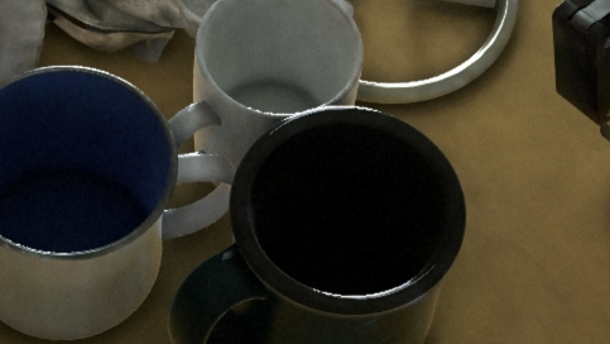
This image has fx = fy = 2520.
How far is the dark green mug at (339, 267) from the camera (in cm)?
116.1
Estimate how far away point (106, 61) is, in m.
1.230
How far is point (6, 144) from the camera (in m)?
1.143
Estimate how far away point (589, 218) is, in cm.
121.5
